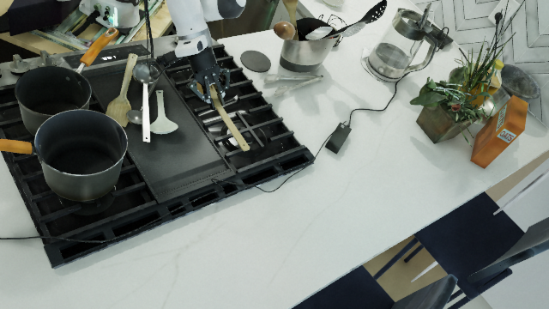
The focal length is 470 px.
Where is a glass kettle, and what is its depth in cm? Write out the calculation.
Position in the image: (387, 54)
Endpoints: (388, 77), (430, 8)
Span in pixels = √((430 − 388)² + (77 − 8)²) = 81 px
Actual span ≈ 28.8 cm
Depth = focal length × actual span / span in pixels = 470 × 28.8 / 81 = 167.1 cm
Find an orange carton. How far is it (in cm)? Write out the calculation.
Position in the image: (493, 130)
Endpoints: (472, 162), (527, 103)
Span in pixels = √((527 − 472)² + (162 − 103)²) = 81 px
Actual span ≈ 27.1 cm
Depth = focal length × actual span / span in pixels = 470 × 27.1 / 81 = 157.2 cm
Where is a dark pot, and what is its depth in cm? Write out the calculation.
Position in the image: (72, 148)
Endpoints: (45, 178), (96, 111)
Span in pixels = √((96 − 45)² + (178 − 111)²) = 84 px
Actual span ≈ 19.1 cm
Depth = focal length × actual span / span in pixels = 470 × 19.1 / 84 = 106.9 cm
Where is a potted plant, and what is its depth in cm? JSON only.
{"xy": [457, 112], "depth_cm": 160.1}
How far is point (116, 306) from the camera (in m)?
1.016
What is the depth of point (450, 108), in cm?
161.2
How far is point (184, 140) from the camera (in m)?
1.323
